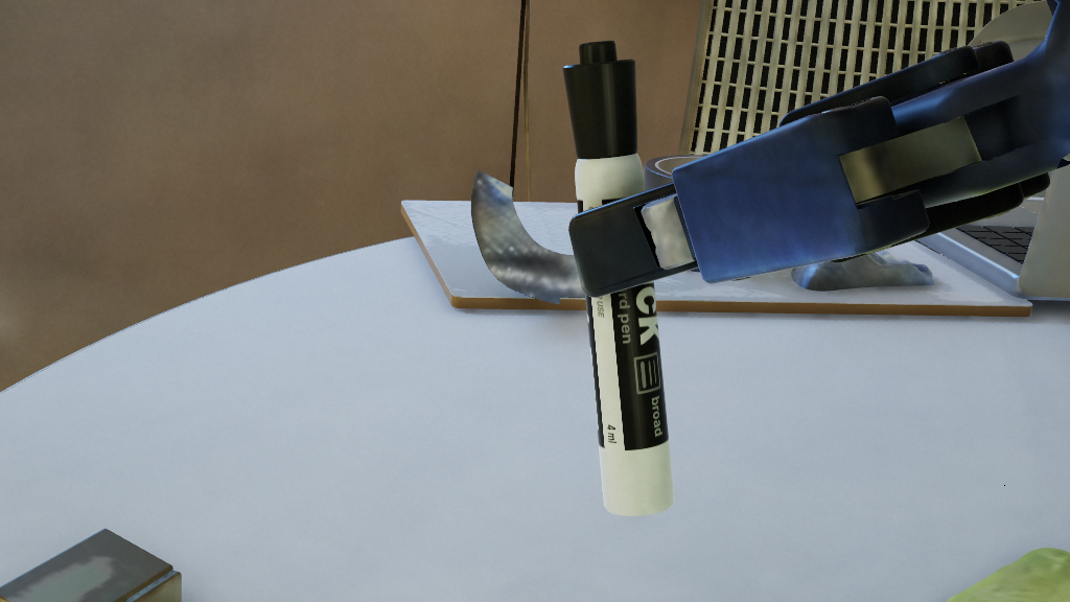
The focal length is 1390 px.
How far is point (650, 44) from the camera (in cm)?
212.4
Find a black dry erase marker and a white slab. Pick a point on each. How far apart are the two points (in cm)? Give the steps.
Black dry erase marker: at (624, 409), depth: about 34.9 cm
White slab: at (468, 251), depth: about 74.6 cm
Difference across the image: about 7.9 cm
Depth difference = 74.6 - 34.9 = 39.7 cm
Straight-line distance = sqrt(difference across the image^2 + depth difference^2) = sqrt(7.9^2 + 39.7^2) = 40.5 cm
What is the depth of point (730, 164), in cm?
27.6
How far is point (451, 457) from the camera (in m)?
0.494
